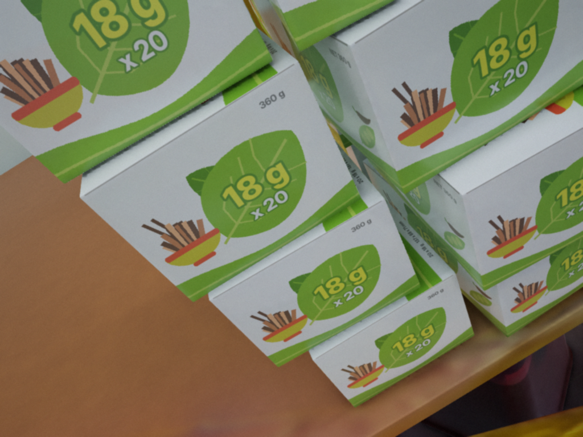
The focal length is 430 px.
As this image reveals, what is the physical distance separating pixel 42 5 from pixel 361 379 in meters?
0.240

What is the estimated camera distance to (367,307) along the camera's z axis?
9.05 inches

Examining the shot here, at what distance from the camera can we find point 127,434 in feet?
1.122

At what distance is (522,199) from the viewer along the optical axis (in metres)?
0.183

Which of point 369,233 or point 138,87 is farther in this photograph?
point 369,233

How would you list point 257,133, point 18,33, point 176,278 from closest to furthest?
point 18,33 → point 257,133 → point 176,278

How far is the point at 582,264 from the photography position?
0.251 metres

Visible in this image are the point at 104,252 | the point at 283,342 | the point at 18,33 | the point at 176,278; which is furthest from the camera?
the point at 104,252

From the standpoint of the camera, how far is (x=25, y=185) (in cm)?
84.5

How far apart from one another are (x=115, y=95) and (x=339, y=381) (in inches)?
7.73

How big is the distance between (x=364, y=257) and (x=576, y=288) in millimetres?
155

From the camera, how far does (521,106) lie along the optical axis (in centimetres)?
17.7

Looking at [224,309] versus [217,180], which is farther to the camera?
[224,309]

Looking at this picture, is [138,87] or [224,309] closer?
[138,87]

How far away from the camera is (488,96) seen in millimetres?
169

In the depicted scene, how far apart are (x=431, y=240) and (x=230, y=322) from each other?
188 millimetres

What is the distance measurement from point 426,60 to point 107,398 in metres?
0.376

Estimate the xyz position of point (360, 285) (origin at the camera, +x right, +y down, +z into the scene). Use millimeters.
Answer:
(35, 34, 217)

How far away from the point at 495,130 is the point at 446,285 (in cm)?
9.1

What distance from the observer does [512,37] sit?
157 millimetres

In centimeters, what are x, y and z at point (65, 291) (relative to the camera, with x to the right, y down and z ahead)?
(-27.6, 8.9, 52.3)

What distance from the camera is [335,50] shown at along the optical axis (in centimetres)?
15.6

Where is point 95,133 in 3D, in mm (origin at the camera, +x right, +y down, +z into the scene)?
(-70, -30, 153)
